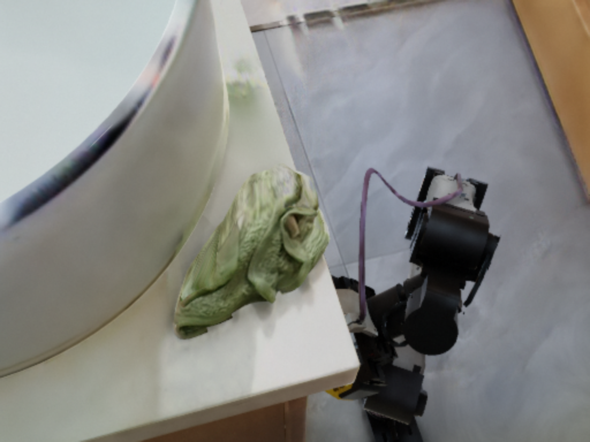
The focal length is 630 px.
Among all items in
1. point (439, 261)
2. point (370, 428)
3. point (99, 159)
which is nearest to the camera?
point (99, 159)

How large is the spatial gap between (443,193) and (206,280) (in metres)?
0.468

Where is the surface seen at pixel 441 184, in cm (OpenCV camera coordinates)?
(20.2, -5.0, 86.2)

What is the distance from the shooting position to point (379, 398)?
856 millimetres

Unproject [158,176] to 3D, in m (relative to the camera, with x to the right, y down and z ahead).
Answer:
(-0.082, -0.027, 0.376)

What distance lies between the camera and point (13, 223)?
11.62 inches

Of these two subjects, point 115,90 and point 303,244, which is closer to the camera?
point 303,244

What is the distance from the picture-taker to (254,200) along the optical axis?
1.389ft

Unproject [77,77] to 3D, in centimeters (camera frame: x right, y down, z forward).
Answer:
(-17.4, -11.5, 50.3)

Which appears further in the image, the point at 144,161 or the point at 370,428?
the point at 370,428

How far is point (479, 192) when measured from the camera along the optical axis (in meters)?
0.911

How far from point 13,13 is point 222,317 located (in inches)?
12.53

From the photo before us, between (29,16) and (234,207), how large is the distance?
259 mm

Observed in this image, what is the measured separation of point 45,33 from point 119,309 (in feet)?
0.822

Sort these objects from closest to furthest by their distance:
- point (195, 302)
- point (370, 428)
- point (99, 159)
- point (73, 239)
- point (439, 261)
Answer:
point (99, 159), point (73, 239), point (195, 302), point (439, 261), point (370, 428)

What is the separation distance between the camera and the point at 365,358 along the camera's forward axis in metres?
0.732

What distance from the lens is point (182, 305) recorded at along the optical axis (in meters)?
0.413

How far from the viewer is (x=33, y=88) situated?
1.642ft

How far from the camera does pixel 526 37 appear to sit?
138.0cm

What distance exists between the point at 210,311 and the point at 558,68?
108.4 centimetres

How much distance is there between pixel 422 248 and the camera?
708mm

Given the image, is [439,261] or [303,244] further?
[439,261]

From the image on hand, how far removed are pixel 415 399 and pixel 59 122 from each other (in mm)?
596
